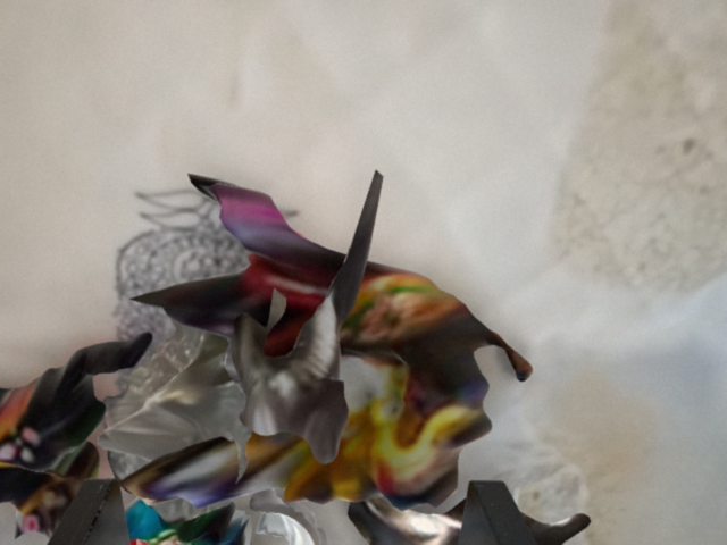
**Question:** Tell me the horizontal and vertical moves to align the end effector with the spiked grey scrap located at x=308, y=375. (in inches)
**Answer:** 0.2 to the right, 0.3 up

**Question:** Along the approach direction, how far must the gripper still advance to reach the crumpled multicolored scrap located at x=24, y=450 in inches?
**Answer:** 2.3

**Question:** Left or right: where is the crumpled multicolored scrap located at x=24, y=450 relative to the jaws?
**Answer:** left

**Question:** Compute the depth of the spiked grey scrap located at x=308, y=375 in camera coordinates. (in inches)
**Answer:** 5.5

**Question:** The point at x=428, y=475, relative to the gripper: left side or right side?
**Answer:** right

**Question:** L/R offset to the point at x=28, y=443 from the tips in inches?
**Answer:** 4.1 to the left

**Question:** Tell me how much farther the gripper must advance to line up with the point at x=428, y=475. (in inches)
**Answer:** 1.6

**Question:** Give me the in-plane correction for aiming the gripper at the point at x=289, y=259. (in inches)
**Answer:** 0.1 to the left, 1.5 up

